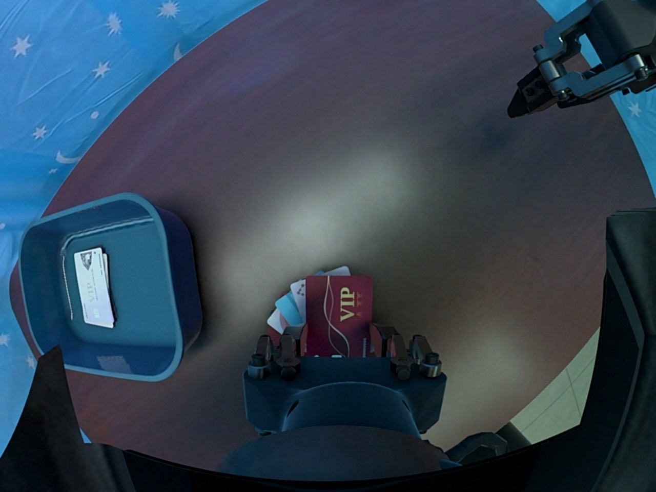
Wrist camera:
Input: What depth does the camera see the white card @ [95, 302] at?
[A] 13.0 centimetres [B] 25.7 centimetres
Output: B
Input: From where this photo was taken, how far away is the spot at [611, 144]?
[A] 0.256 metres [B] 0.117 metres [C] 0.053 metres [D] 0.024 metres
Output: A
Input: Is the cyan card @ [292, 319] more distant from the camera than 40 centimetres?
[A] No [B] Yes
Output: A
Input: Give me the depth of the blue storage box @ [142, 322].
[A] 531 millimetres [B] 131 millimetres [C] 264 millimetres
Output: C
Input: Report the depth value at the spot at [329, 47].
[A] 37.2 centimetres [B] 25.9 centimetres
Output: B
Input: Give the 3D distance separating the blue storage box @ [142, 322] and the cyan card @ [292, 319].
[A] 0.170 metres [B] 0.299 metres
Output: A
